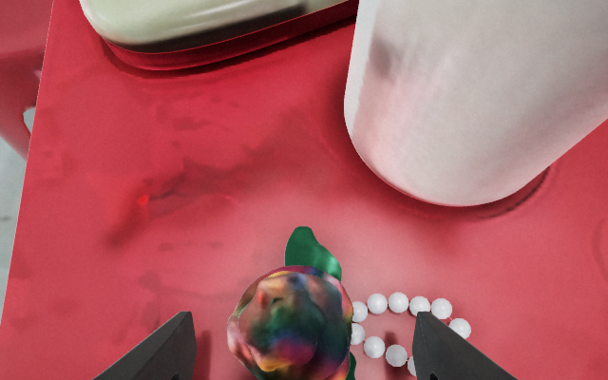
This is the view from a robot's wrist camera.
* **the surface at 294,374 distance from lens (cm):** 11.5
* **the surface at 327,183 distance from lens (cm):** 16.0
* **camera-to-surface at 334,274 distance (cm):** 13.2
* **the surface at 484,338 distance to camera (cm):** 13.8
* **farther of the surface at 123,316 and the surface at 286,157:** surface at 286,157
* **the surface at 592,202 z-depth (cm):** 15.7
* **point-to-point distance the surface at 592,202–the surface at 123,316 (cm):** 17.9
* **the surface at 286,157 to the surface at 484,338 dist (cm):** 9.7
